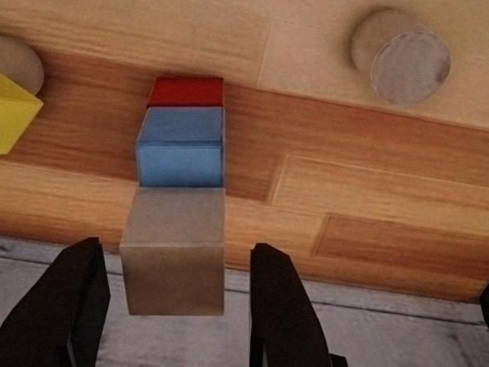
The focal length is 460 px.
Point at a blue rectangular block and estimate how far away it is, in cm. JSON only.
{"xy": [177, 135], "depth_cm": 15.0}
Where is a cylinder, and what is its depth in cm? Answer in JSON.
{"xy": [382, 54], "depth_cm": 16.1}
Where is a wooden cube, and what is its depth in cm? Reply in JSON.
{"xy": [190, 257], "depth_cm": 13.0}
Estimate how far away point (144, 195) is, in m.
0.149
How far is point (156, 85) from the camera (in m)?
0.188
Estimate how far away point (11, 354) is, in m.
0.100
